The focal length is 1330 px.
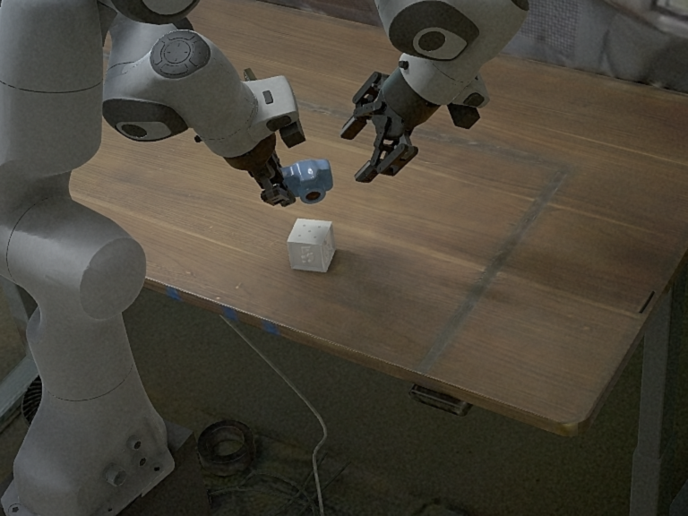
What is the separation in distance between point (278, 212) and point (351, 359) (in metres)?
0.328

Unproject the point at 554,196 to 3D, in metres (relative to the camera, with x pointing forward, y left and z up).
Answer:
(1.993, -0.316, 0.092)

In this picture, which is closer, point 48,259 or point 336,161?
point 48,259

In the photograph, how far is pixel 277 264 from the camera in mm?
1938

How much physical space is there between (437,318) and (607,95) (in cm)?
58.8

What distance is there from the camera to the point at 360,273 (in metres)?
1.904

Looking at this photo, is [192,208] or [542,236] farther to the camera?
[192,208]

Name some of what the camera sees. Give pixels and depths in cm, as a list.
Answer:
- tape roll (218, 434): 284.2 cm
- white cube (317, 253): 189.8 cm

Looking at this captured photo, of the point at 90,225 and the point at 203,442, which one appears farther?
the point at 203,442

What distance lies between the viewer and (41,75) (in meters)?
1.317

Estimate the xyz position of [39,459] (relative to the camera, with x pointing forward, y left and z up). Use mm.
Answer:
(1562, 357, -236)

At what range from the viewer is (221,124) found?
1.636 meters

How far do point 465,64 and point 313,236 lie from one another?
0.382 m

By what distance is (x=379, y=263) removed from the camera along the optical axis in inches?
75.45

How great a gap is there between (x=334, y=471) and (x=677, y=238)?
3.639 ft

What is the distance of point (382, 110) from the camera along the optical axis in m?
1.754

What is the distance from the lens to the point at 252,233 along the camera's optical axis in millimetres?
1999

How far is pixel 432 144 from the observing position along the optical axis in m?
2.125
